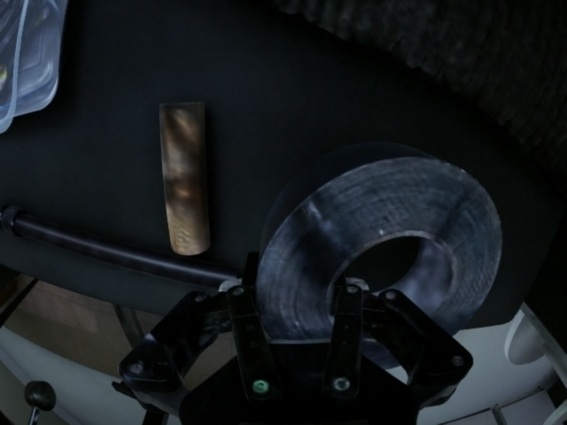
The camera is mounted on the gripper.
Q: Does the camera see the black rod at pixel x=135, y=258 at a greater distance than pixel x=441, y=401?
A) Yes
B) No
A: A) Yes
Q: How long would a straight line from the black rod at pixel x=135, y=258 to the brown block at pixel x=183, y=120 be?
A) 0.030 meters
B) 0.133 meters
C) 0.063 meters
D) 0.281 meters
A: B) 0.133 meters
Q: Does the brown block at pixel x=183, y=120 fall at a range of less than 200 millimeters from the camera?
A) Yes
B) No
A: A) Yes
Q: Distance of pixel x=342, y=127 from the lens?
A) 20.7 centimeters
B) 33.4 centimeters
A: A) 20.7 centimeters
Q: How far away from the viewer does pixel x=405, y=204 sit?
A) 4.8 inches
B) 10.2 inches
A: A) 4.8 inches
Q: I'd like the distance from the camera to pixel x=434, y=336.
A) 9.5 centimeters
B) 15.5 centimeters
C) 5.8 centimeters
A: A) 9.5 centimeters
